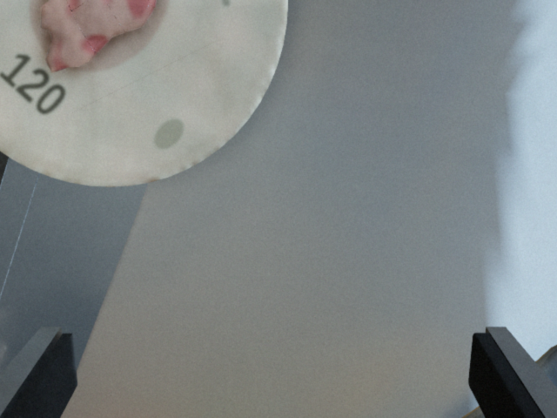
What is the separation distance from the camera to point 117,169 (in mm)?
170

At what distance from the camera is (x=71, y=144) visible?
0.557 ft

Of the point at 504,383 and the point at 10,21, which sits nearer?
the point at 504,383

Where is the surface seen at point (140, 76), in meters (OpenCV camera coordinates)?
(-0.035, -0.034, 0.167)

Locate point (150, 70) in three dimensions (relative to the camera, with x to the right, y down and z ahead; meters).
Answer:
(-0.033, -0.036, 0.166)

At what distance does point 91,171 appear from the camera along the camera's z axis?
171mm

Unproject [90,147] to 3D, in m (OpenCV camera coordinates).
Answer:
(-0.049, -0.016, 0.170)

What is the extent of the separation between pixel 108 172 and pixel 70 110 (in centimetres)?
1.9

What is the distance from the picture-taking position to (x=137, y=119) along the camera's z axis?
0.17 metres

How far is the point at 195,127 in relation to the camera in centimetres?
16.8

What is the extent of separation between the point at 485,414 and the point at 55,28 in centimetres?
13.2

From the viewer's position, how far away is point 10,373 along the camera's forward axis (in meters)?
0.12

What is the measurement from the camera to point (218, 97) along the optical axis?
0.17 m

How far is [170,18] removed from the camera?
0.16 metres

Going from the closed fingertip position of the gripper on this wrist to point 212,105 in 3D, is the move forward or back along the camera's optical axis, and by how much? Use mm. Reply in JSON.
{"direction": "forward", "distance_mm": 32}

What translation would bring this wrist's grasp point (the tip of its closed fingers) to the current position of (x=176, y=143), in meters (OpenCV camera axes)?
(-0.026, -0.048, 0.033)

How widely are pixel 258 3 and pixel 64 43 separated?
0.160 feet

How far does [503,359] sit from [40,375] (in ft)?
0.28

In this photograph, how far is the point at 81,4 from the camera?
0.518ft

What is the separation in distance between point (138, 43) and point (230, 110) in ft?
0.09

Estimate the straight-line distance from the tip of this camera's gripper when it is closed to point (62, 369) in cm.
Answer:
4.2

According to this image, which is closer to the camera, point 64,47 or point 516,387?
point 516,387

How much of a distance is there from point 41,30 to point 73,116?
2.3cm

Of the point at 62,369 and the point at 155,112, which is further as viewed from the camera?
the point at 155,112

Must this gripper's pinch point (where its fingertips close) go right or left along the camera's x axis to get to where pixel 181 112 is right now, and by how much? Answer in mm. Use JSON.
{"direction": "left", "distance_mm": 24}
